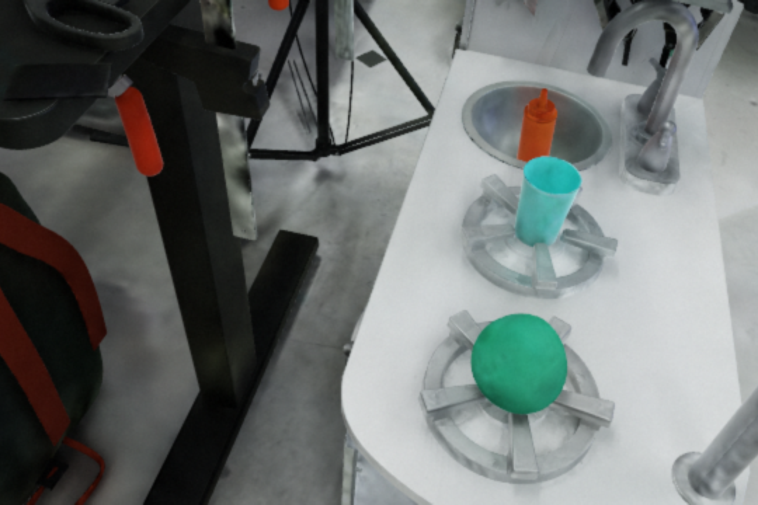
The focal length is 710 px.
Does the green ball have a width larger than 3 cm? True or false? -> true
Before I go further, how long is the teal cup? -> 7.9 cm
Quick check: width of the teal cup? -> 4.4 cm
How far from the camera would you say the sink faucet seen at (628, 21) is? -> 64.2 cm
Camera distance of the teal cup? -> 59.3 cm
